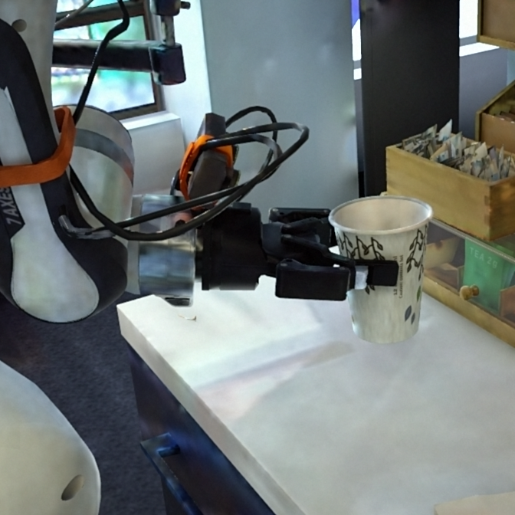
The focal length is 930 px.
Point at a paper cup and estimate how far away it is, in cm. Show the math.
Pixel: (359, 224)
Opposite edges: (364, 340), (383, 195)
Size in the image = √((383 − 364)² + (340 − 195)²) = 146 px
Real size ≈ 13.2 cm
Distance from the camera = focal length × real size / size in the image = 930 × 13.2 / 146 = 84.1 cm
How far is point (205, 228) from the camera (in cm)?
77.7
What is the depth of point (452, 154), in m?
1.007
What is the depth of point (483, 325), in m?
0.980
